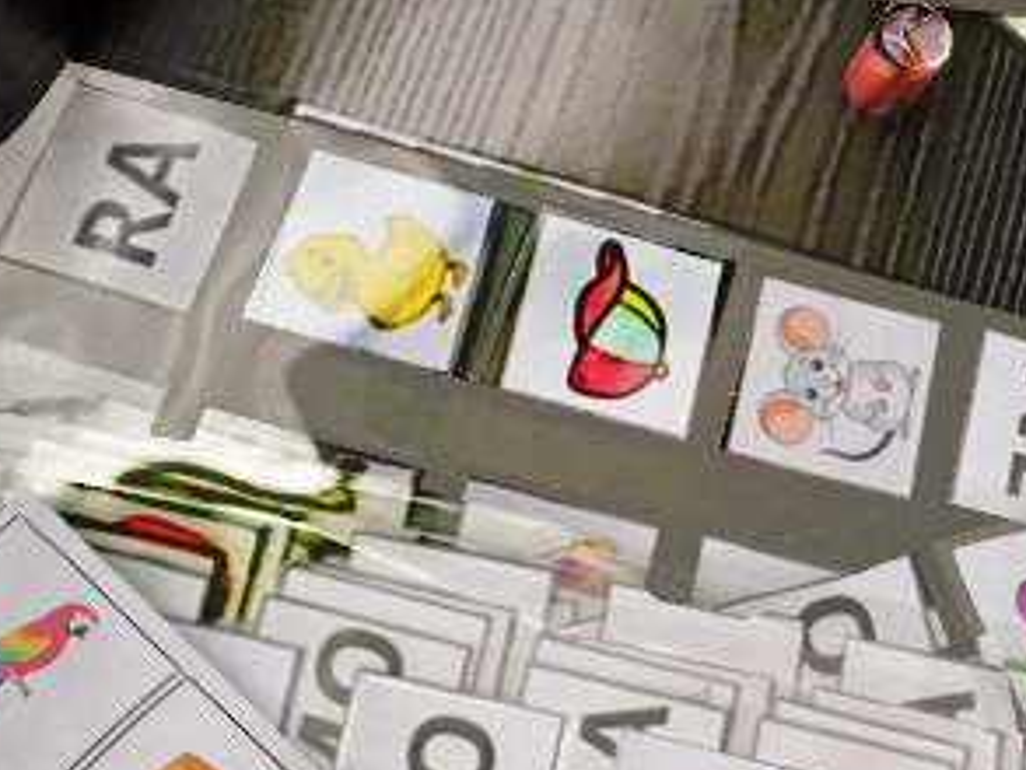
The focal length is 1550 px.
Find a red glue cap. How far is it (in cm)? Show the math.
Pixel: (884, 78)
Edge pixels: (857, 108), (934, 10)
Apparent size = √((934 − 857)² + (108 − 10)²) = 125 px
Actual size ≈ 3.5 cm
Depth = focal length × actual size ÷ apparent size = 1550 × 3.5 ÷ 125 = 43.4 cm
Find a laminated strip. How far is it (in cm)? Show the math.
Pixel: (737, 383)
Edge pixels: (487, 506), (574, 163)
Apparent size = √((574 − 487)² + (506 − 163)²) = 354 px
Actual size ≈ 9.5 cm
Depth = focal length × actual size ÷ apparent size = 1550 × 9.5 ÷ 354 = 41.6 cm
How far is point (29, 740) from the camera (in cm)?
34.1
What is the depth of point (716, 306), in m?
0.40
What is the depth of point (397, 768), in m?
0.36
